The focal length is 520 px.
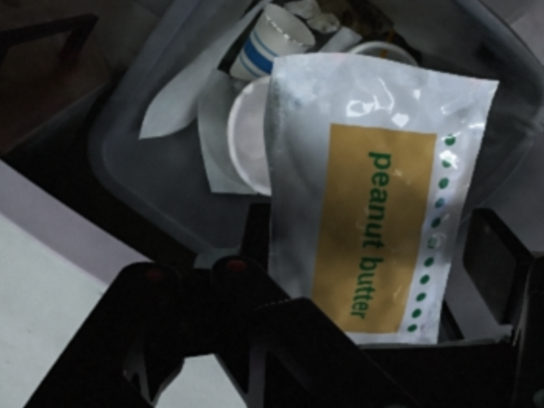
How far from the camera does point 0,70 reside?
358 millimetres

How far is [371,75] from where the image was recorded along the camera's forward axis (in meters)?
0.145

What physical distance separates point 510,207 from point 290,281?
569 millimetres

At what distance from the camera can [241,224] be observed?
649mm

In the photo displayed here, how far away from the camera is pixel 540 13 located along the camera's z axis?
0.977 metres

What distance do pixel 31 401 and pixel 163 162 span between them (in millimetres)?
567

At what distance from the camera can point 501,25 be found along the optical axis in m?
0.479

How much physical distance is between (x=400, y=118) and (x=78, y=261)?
155 mm

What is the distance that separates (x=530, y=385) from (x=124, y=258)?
0.206 m

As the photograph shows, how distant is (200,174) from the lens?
0.667 m

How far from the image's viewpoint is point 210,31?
0.621m

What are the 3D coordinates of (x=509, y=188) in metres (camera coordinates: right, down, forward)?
(0.331, -0.013, 0.681)

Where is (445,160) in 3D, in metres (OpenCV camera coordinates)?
(0.052, -0.012, 0.151)

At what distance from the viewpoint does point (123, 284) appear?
11.0 centimetres

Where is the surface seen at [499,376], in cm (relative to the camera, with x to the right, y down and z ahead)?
(4.2, 3.4, 8.9)

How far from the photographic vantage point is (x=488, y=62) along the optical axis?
21.34 inches
